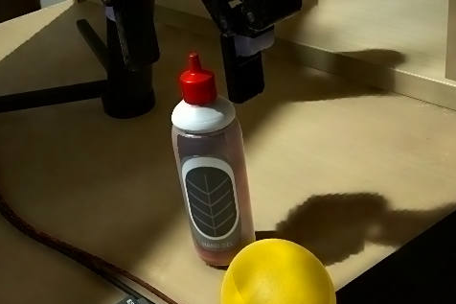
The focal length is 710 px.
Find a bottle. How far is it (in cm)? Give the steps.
Pixel: (210, 153)
Endpoints: (181, 185), (247, 176)
Size in the image = √((247 - 181)² + (185 - 176)²) = 67 px
Physical size ≈ 4.0 cm
Depth = focal length × physical size / size in the image = 710 × 4.0 / 67 = 42.4 cm
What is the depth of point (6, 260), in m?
0.475
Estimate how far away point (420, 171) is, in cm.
52.0
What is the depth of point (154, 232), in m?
0.486
